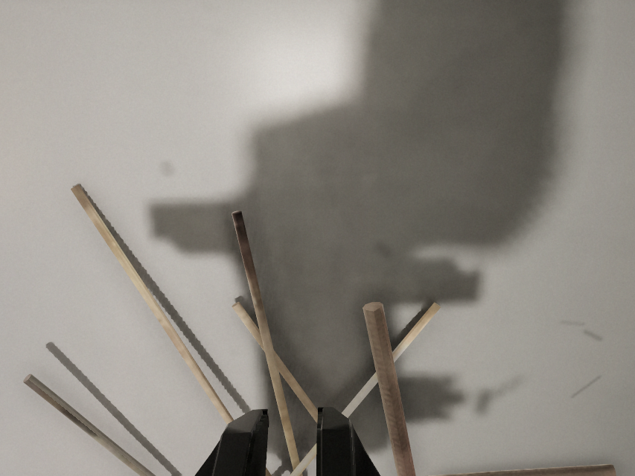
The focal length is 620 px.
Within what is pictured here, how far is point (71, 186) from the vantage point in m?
0.211

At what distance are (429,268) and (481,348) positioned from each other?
41mm

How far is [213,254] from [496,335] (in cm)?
11.1

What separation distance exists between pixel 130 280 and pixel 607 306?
17.7 centimetres

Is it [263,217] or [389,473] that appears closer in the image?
[263,217]

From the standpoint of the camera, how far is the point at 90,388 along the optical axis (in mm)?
244

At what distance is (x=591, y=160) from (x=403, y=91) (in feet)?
0.226

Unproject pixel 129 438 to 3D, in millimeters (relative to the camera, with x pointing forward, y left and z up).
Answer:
(254, 77, -82)

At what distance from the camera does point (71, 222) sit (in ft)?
0.708

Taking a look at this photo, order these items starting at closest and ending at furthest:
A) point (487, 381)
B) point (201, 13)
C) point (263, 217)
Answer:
point (201, 13), point (263, 217), point (487, 381)

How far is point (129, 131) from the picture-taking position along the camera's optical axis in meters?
0.203

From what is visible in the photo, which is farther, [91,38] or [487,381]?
[487,381]

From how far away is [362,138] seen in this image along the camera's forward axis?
0.206 meters

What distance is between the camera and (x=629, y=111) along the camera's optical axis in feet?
0.668

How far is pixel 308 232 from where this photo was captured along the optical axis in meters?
0.219

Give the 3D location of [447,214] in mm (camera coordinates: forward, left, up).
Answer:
(217, -46, 8)

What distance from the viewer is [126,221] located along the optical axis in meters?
0.216
